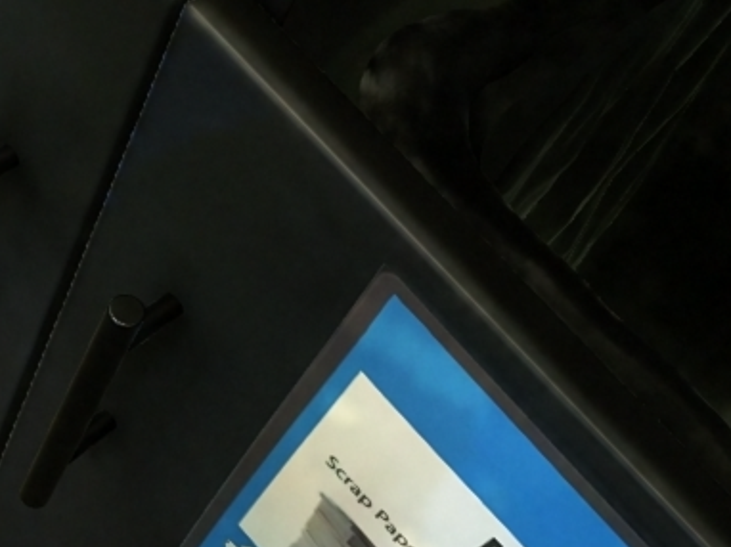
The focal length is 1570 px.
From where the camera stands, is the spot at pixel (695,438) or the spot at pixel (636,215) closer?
The spot at pixel (695,438)
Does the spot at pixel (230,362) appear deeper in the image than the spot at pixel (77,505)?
No
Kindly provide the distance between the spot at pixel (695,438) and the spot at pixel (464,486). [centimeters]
7.1 cm
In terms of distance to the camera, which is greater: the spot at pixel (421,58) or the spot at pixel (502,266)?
The spot at pixel (421,58)
